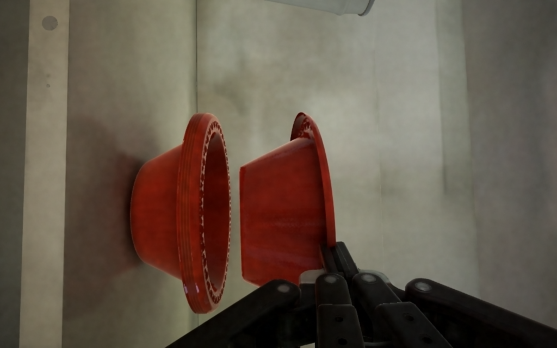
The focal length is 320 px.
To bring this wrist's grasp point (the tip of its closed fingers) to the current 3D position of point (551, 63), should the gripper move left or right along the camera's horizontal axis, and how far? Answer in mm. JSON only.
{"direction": "right", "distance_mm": 254}

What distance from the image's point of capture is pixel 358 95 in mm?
462

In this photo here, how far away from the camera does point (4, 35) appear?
454 millimetres

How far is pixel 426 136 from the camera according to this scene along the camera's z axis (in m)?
0.465

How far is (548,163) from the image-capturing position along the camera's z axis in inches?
13.31

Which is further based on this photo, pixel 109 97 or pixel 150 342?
pixel 150 342

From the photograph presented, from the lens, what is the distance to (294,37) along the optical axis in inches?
18.27

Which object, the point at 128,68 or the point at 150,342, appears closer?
the point at 128,68

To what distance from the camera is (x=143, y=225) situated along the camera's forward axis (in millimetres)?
211

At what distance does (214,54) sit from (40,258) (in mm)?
373

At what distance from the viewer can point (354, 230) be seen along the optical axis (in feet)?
1.472

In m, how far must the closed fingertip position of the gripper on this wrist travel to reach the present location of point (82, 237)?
0.127

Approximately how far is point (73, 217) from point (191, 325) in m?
0.292

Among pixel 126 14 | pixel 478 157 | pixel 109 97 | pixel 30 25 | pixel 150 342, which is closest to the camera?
pixel 30 25

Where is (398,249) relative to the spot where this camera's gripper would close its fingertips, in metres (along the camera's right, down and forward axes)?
(0.142, 0.060, 0.284)

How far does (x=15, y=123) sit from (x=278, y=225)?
46.3 cm

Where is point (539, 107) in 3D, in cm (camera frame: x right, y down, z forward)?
(28.1, -7.1, 34.7)

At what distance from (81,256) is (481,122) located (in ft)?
1.578

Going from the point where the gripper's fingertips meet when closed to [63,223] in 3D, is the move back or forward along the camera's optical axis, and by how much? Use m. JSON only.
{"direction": "back", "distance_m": 0.019}

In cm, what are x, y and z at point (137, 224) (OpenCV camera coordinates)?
(-9.3, 3.3, 21.3)

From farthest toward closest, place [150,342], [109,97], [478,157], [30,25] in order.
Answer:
[478,157]
[150,342]
[109,97]
[30,25]

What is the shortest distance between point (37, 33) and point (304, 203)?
156mm

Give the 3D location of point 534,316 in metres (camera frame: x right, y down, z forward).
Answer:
(0.285, 0.159, 0.359)

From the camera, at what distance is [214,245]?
0.979 ft

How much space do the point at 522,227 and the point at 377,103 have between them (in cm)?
23.4

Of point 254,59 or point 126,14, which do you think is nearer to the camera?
point 126,14

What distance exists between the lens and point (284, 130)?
454mm
